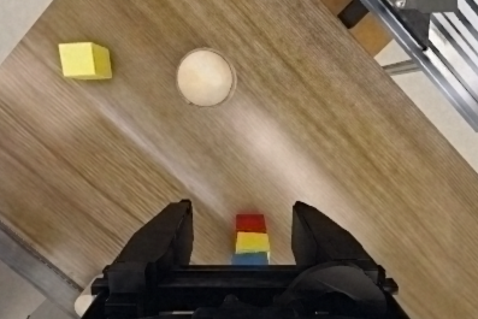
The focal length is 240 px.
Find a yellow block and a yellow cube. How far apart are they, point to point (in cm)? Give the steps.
Yellow block: pixel (249, 242), depth ~ 21.4 cm
Yellow cube: pixel (76, 60), depth ~ 21.4 cm
Offset in the image plane ~ 22.6 cm
Depth offset = 21.4 - 21.4 = 0.0 cm
Straight-line distance = sqrt(offset in the image plane**2 + depth offset**2) = sqrt(22.6**2 + 0.0**2) = 22.6 cm
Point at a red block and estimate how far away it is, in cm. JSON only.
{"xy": [258, 220], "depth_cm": 24.7}
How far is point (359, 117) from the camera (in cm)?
24.6
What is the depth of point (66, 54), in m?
0.21
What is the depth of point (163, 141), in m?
0.25
